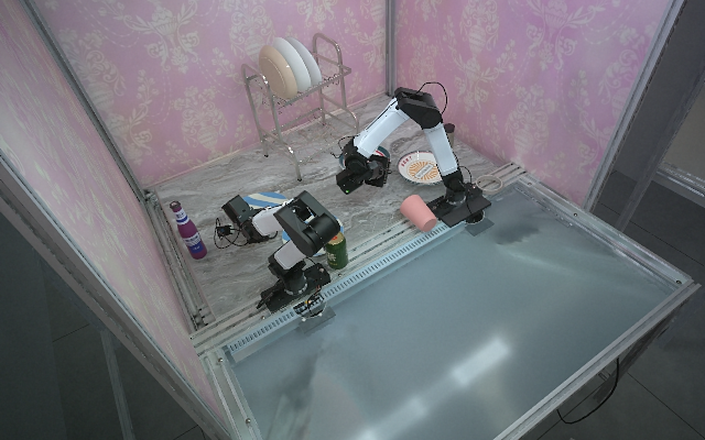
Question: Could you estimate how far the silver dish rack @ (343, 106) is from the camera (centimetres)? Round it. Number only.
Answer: 167

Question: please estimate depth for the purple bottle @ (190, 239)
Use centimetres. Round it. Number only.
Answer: 129

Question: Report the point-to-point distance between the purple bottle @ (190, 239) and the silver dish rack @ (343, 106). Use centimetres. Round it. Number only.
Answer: 78

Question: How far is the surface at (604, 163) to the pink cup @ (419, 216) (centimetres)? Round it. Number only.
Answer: 57

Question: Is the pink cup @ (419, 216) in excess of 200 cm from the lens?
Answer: no

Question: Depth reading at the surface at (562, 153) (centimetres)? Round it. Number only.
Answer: 138

